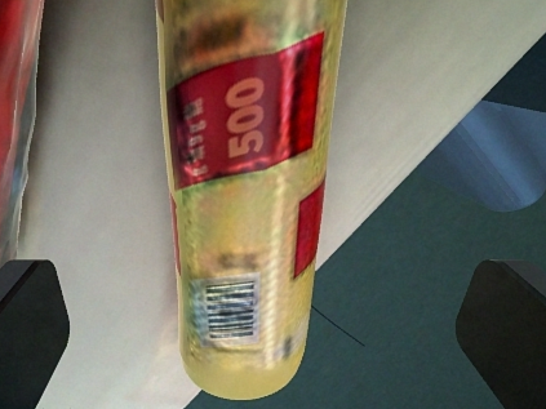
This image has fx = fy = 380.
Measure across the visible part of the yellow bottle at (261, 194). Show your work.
Physical size ~ 5.4 cm
Edges: (169, 194), (323, 194)
Size in pixels = 323 - 169 = 154 px
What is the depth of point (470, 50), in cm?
17.0
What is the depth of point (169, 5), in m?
0.103
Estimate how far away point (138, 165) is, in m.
0.163
